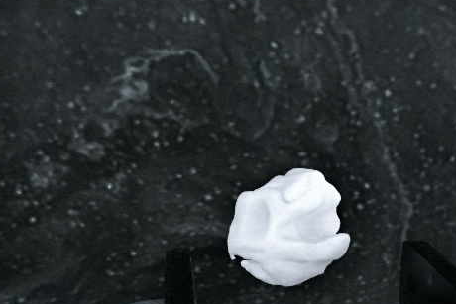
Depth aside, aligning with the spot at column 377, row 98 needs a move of 0.03m right and 0.05m up.
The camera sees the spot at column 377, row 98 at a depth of 0.17m.
